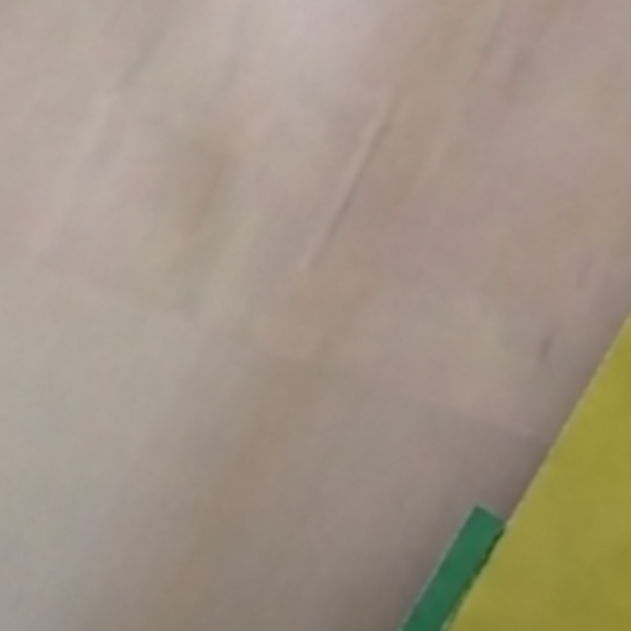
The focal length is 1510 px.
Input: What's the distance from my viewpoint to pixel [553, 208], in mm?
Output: roughly 177mm
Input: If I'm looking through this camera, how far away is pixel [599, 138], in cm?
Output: roughly 18.0cm
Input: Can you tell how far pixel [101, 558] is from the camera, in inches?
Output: roughly 6.5in
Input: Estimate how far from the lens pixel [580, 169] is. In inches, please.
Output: roughly 7.0in
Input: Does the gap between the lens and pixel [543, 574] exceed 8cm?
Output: yes
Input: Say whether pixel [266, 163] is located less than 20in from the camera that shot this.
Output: yes
